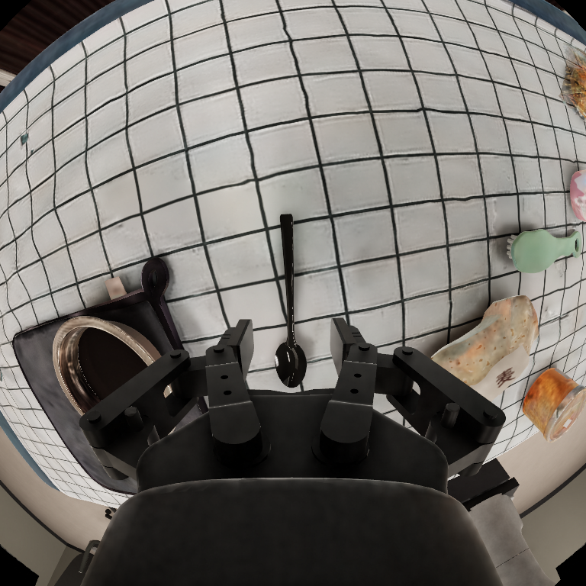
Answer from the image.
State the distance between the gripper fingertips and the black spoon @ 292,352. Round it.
Approximately 7 centimeters.
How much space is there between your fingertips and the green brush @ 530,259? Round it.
Approximately 23 centimeters.
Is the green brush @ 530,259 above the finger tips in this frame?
Yes.
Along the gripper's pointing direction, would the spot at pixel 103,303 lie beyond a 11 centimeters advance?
no
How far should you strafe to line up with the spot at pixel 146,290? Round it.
Close to 12 centimeters left.
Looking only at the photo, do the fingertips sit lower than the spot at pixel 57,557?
No.
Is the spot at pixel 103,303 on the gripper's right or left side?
Left, that's it.
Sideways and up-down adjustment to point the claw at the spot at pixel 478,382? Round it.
16 centimeters right and 6 centimeters down to line up with the spot at pixel 478,382.
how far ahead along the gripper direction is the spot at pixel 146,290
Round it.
About 5 centimeters.
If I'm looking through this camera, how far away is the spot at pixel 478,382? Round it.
Looks like 19 centimeters.
